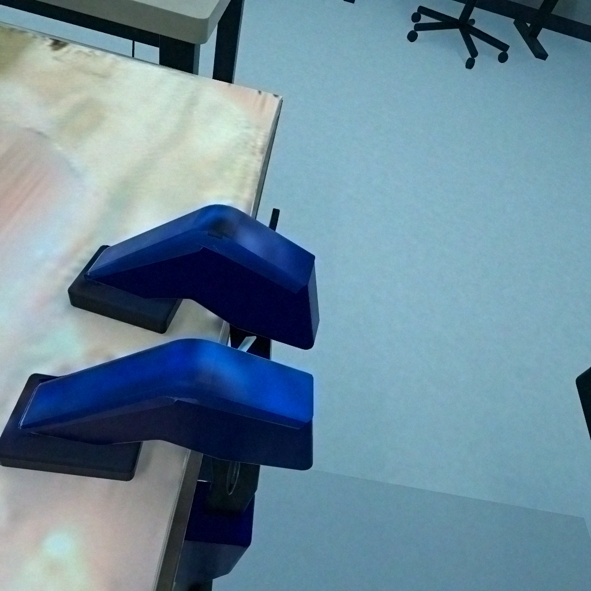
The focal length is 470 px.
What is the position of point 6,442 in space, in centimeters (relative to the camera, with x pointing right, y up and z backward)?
(-7.1, -3.6, -11.5)

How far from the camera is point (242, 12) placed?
2.544 ft

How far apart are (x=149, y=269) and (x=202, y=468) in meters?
0.136

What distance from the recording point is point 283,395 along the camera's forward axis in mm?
107

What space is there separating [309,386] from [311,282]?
1.40 inches

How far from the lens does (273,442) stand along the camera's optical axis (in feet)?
0.382

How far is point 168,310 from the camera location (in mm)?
151

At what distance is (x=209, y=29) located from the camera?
1.361 ft

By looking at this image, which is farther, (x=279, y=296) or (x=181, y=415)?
(x=279, y=296)

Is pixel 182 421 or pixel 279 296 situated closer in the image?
pixel 182 421

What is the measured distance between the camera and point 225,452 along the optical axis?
122 mm

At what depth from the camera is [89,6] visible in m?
0.393

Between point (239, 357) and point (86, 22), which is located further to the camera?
point (86, 22)

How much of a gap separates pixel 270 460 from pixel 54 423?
5.4 centimetres

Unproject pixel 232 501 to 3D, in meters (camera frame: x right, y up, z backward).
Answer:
(-0.022, -0.071, -0.160)

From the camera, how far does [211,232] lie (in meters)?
0.123

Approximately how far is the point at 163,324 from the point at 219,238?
4.2cm
